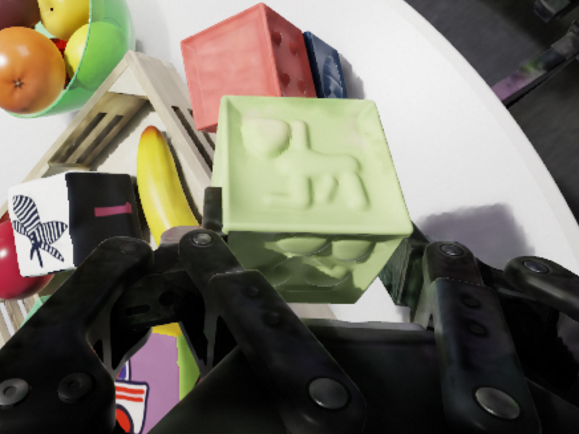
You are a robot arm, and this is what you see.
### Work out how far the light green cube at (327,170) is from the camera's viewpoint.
~14.6 cm

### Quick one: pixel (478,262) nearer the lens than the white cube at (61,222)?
yes

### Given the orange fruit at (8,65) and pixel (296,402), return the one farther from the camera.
the orange fruit at (8,65)

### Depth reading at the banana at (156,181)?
~35.2 cm

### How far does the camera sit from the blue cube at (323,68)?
~29.3 cm

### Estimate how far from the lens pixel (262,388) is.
~8.2 cm

